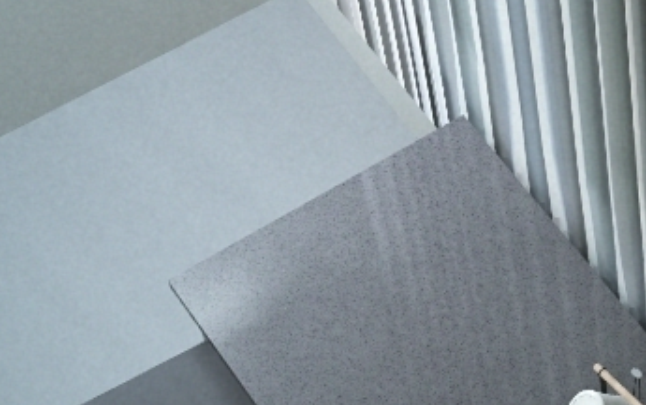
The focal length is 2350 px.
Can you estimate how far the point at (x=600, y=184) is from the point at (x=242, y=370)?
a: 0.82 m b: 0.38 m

a

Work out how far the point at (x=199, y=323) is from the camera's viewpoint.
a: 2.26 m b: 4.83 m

b

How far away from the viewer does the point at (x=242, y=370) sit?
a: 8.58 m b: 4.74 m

b

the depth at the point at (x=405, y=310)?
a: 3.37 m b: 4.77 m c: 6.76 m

b

